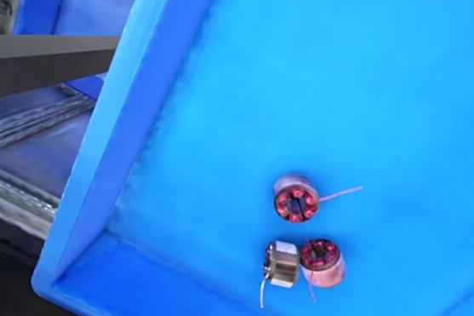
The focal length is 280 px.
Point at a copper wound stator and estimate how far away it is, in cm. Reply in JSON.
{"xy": [282, 272], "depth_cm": 23.6}
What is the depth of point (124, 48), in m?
0.153
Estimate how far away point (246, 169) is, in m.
0.247
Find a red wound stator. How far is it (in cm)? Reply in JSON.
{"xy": [296, 211], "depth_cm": 23.1}
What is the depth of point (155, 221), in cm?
27.8
